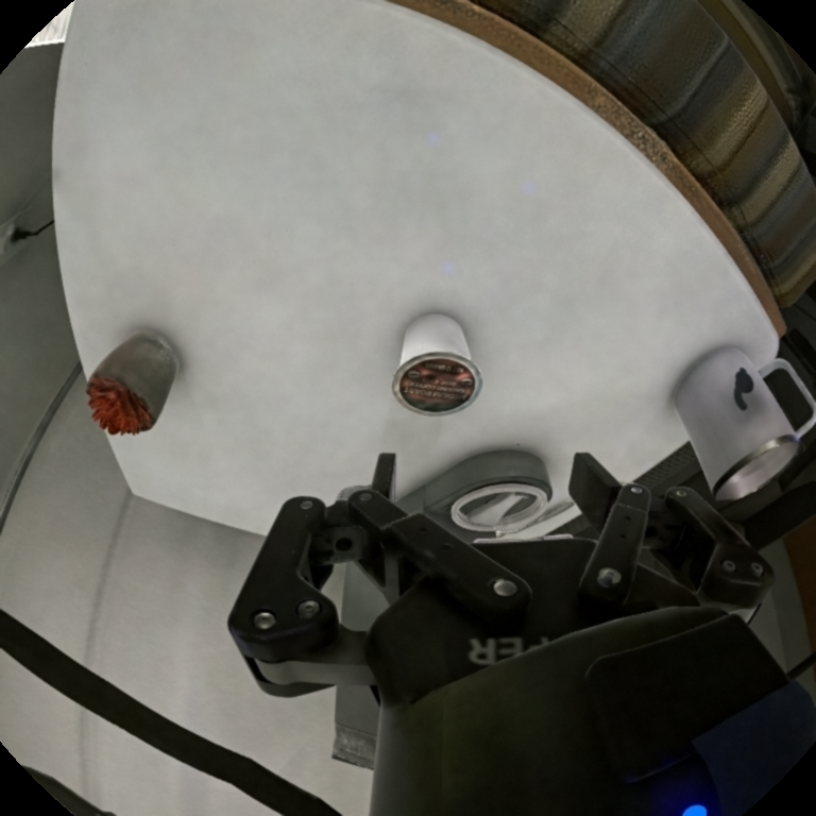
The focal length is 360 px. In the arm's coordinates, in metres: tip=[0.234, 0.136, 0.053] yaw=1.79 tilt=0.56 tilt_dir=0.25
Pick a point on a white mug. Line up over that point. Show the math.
White mug: at (721, 421)
Where the gripper would land: (473, 390)
Error right in the picture ≈ 0.196 m
Error up in the picture ≈ -0.016 m
Picture right, in the arm's axes = (cos(yaw), sin(yaw)) = (cos(1.79), sin(1.79)) = (-0.217, 0.976)
Picture up, in the arm's axes = (-sin(yaw), cos(yaw)) = (-0.976, -0.217)
Move = error right * picture right + error up * picture up = 0.196 * (-0.217, 0.976) + (-0.016) * (-0.976, -0.217) = (-0.027, 0.195) m
Target = tip + move = (0.234, 0.136) + (-0.027, 0.195) = (0.207, 0.331) m
Distance to move = sqrt((-0.027)^2 + 0.195^2) = 0.197 m
Lined up to begin with (within 0.02 m)? 0.197 >= 0.02, so no
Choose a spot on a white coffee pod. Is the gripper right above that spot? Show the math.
White coffee pod: at (421, 384)
Where the gripper would land: (473, 390)
Error right in the picture ≈ -0.029 m
Error up in the picture ≈ 0.005 m
Picture right, in the arm's axes = (cos(yaw), sin(yaw)) = (cos(1.79), sin(1.79)) = (-0.217, 0.976)
Picture up, in the arm's axes = (-sin(yaw), cos(yaw)) = (-0.976, -0.217)
Move = error right * picture right + error up * picture up = -0.029 * (-0.217, 0.976) + 0.005 * (-0.976, -0.217) = (0.001, -0.029) m
Target = tip + move = (0.234, 0.136) + (0.001, -0.029) = (0.235, 0.107) m
Distance to move = sqrt(0.001^2 + (-0.029)^2) = 0.029 m
Lined up (within 0.02 m)? 0.029 >= 0.02, so no
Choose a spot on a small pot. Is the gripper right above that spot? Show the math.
Small pot: at (136, 370)
Where the gripper would land: (473, 390)
Error right in the picture ≈ -0.214 m
Error up in the picture ≈ 0.020 m
Picture right, in the arm's axes = (cos(yaw), sin(yaw)) = (cos(1.79), sin(1.79)) = (-0.217, 0.976)
Picture up, in the arm's axes = (-sin(yaw), cos(yaw)) = (-0.976, -0.217)
Move = error right * picture right + error up * picture up = -0.214 * (-0.217, 0.976) + 0.020 * (-0.976, -0.217) = (0.027, -0.213) m
Target = tip + move = (0.234, 0.136) + (0.027, -0.213) = (0.261, -0.077) m
Distance to move = sqrt(0.027^2 + (-0.213)^2) = 0.215 m
Lined up (within 0.02 m)? 0.215 >= 0.02, so no
